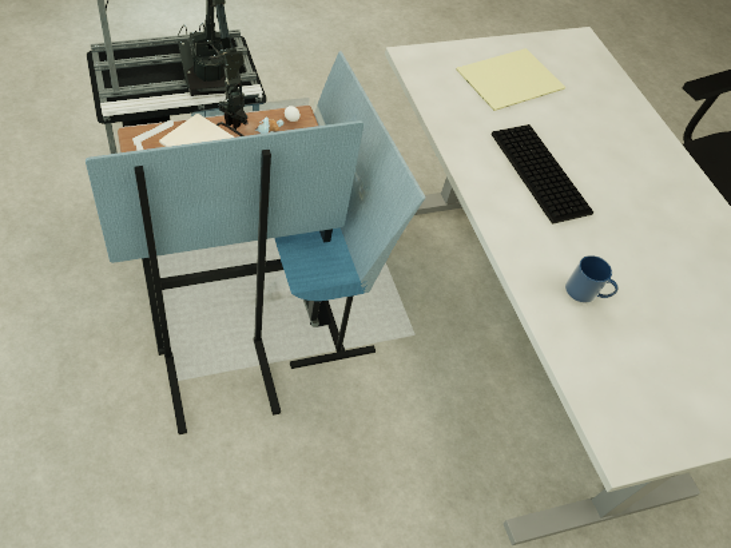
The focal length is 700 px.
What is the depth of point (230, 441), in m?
2.236
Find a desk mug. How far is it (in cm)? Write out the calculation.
Location: (583, 288)
Endpoints: (565, 289), (611, 271)
Size in pixels = √((611 − 565)² + (289 − 271)²) = 49 px
Physical size ≈ 11.4 cm
Distance = focal length × physical size ÷ size in pixels = 700 × 11.4 ÷ 49 = 162.9 cm
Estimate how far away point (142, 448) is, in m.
2.201
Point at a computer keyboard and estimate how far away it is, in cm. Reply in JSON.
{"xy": [532, 147], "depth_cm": 203.2}
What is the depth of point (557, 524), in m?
2.129
